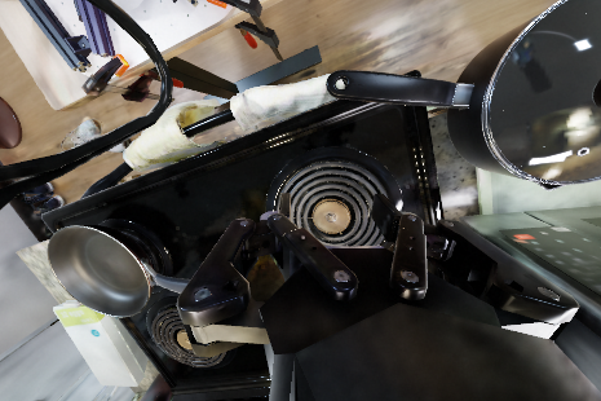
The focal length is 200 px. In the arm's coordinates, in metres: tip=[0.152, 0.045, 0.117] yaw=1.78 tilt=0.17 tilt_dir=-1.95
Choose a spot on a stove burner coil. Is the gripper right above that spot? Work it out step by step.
Stove burner coil: pixel (335, 221)
Where the gripper would land: (327, 163)
Gap right in the picture ≈ 0.018 m
Gap up in the picture ≈ -0.094 m
Picture right, in the arm's axes = (cos(yaw), sin(yaw)) = (cos(1.78), sin(1.78)) = (-0.208, 0.978)
Picture up, in the arm's axes = (-sin(yaw), cos(yaw)) = (-0.978, -0.208)
Move = gap right · picture right + gap up · picture up = 0.018 · (-0.208, 0.978) + (-0.094) · (-0.978, -0.208) = (0.088, 0.037) m
Goal = tip + move = (0.152, 0.045) + (0.088, 0.037) = (0.240, 0.082) m
Distance to move = √(0.088² + 0.037²) = 0.095 m
Lined up (within 0.02 m)? 0.095 ≥ 0.02, so no
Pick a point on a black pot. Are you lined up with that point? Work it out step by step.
Black pot: pixel (425, 92)
Where the gripper would land: (327, 163)
Gap right in the picture ≈ 0.116 m
Gap up in the picture ≈ 0.102 m
Picture right, in the arm's axes = (cos(yaw), sin(yaw)) = (cos(1.78), sin(1.78)) = (-0.208, 0.978)
Picture up, in the arm's axes = (-sin(yaw), cos(yaw)) = (-0.978, -0.208)
Move = gap right · picture right + gap up · picture up = 0.116 · (-0.208, 0.978) + 0.102 · (-0.978, -0.208) = (-0.124, 0.092) m
Goal = tip + move = (0.152, 0.045) + (-0.124, 0.092) = (0.028, 0.137) m
Distance to move = √((-0.124)² + 0.092²) = 0.154 m
Lined up (within 0.02 m)? 0.154 ≥ 0.02, so no
